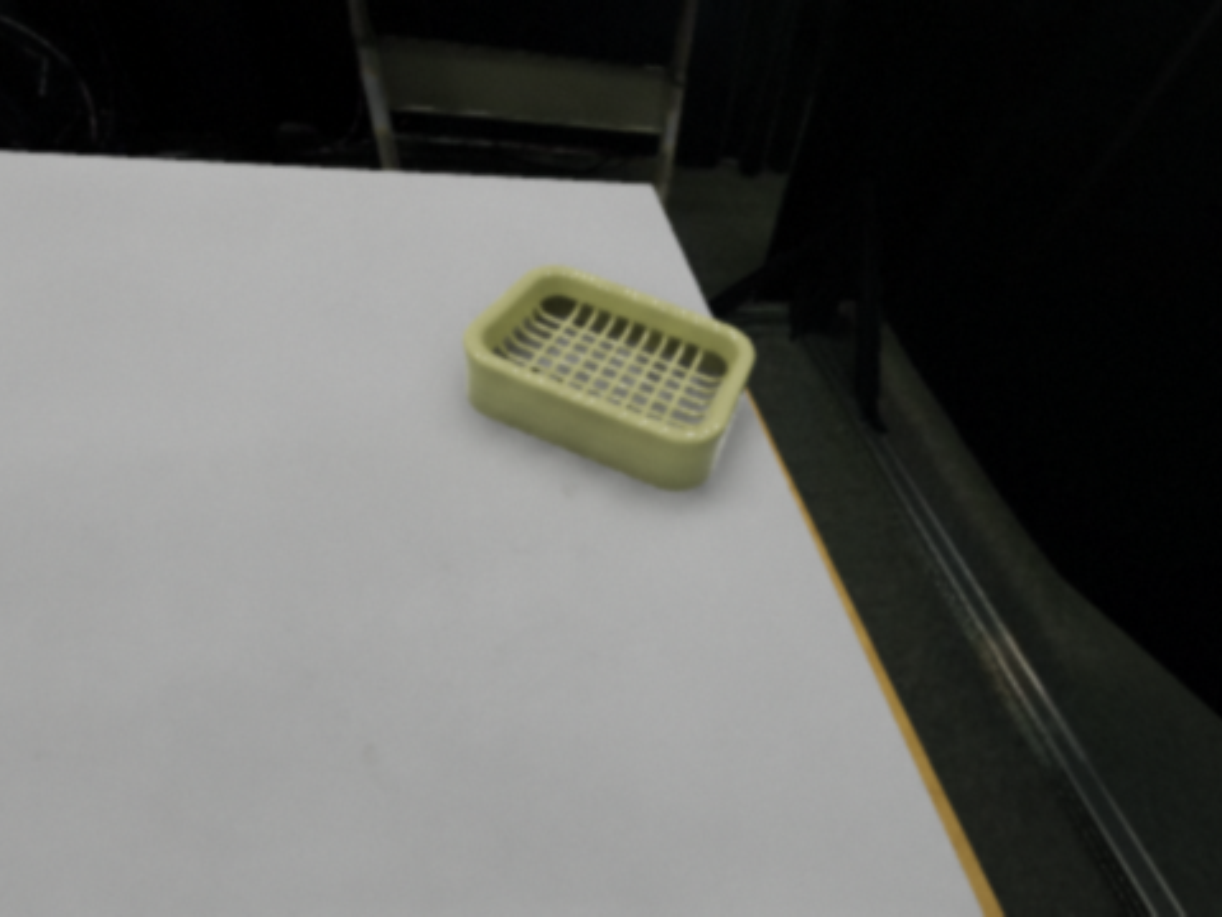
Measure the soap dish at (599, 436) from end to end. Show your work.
Real span ≈ 12.4 cm
Endpoints: (476, 316), (732, 423)
Apparent span = √((732 − 476)² + (423 − 316)²) = 277 px
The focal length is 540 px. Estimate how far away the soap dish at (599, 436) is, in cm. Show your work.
Distance from the camera = focal length × real span / apparent span = 540 × 12.4 / 277 = 24.2 cm
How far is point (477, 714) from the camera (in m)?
0.17
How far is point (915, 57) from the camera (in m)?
0.96
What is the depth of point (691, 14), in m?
1.29
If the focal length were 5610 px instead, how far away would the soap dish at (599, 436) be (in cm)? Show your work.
Distance from the camera = focal length × real span / apparent span = 5610 × 12.4 / 277 = 251.1 cm
